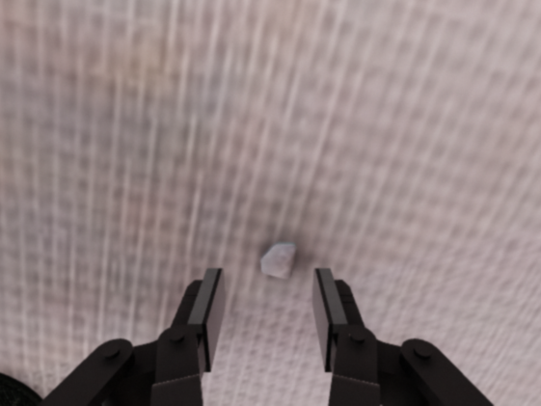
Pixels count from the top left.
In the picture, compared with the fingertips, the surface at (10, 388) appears lower.
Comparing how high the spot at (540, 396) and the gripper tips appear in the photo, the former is lower.
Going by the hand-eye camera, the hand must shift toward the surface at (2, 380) down.
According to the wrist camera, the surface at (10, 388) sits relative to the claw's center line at 3.2 inches down.
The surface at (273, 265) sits 0.8 inches from the gripper's fingertips.
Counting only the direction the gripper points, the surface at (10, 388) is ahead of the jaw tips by 0.8 inches.
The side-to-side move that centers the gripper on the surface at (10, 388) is 5.9 inches left.
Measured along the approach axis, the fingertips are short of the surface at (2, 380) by 0.8 inches.
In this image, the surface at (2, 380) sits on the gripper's left.
